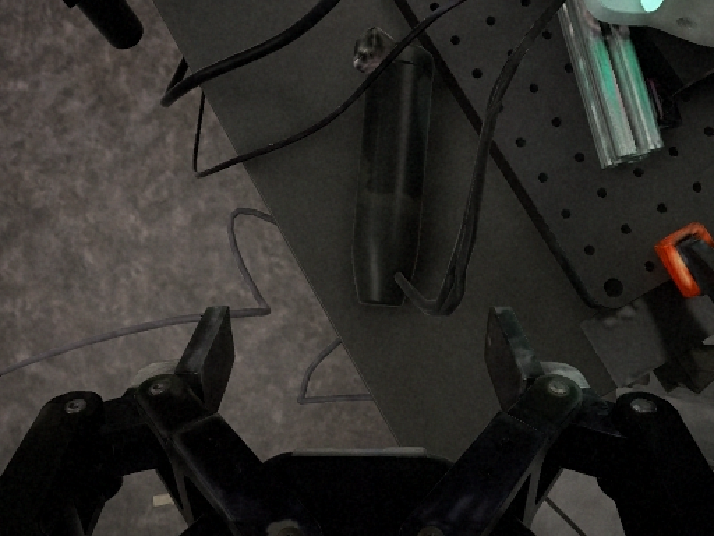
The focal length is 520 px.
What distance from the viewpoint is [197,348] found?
0.489 feet

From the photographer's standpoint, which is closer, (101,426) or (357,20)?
(101,426)

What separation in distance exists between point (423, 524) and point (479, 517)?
1.0 cm

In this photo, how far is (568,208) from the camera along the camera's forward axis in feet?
1.019

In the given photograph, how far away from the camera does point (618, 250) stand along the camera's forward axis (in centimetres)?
30.7

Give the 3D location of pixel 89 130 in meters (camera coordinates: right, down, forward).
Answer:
(-0.697, -0.358, 1.368)

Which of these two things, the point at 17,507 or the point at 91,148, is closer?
the point at 17,507

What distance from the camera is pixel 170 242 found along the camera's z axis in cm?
132.1

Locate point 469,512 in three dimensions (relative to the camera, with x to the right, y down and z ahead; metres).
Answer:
(0.020, 0.044, 0.094)

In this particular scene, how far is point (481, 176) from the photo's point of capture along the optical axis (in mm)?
212

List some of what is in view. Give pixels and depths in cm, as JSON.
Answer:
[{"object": "black cylinder", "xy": [381, 251], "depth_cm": 28.6}]

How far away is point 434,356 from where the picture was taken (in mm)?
316

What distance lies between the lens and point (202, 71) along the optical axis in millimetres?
320

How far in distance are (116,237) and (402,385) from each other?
1.204 metres

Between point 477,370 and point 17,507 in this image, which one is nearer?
point 17,507

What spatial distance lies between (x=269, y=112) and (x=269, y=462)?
267 mm

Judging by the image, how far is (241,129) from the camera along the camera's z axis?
0.335 metres

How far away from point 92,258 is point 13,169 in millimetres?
325
